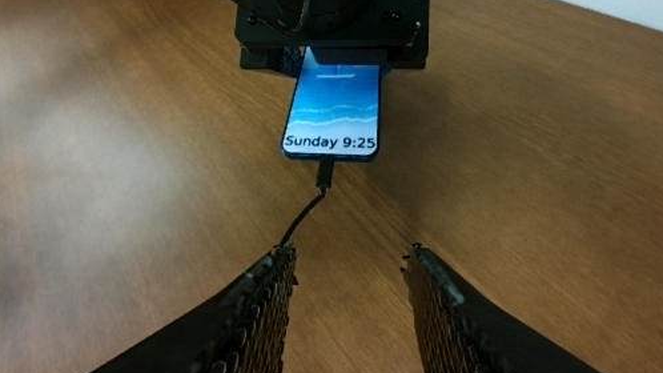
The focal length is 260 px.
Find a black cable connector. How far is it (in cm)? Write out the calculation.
Location: (322, 176)
Opposite edges: (321, 196), (327, 158)
Span in the image = sqrt((327 - 321)**2 + (196 - 158)**2) = 38 px
Real span ~ 2.9 cm
Distance = focal length * real span / span in the image = 260 * 2.9 / 38 = 19.8 cm
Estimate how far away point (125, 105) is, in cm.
33.2
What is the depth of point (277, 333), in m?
0.071
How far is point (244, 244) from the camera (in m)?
0.222
